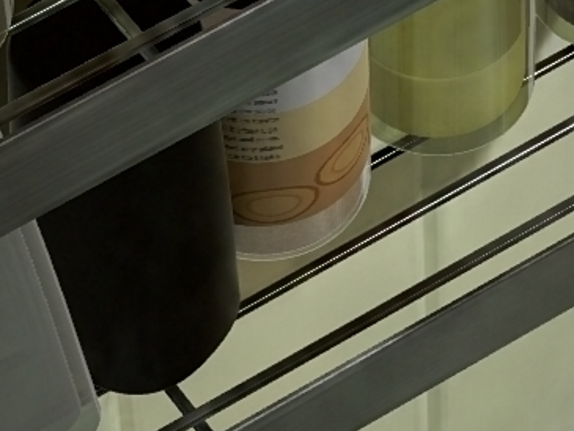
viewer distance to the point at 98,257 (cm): 96.1
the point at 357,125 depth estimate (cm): 99.8
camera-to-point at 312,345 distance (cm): 100.6
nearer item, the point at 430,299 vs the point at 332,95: point at 332,95
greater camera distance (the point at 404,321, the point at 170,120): point at 404,321
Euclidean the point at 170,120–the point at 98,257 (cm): 8.1
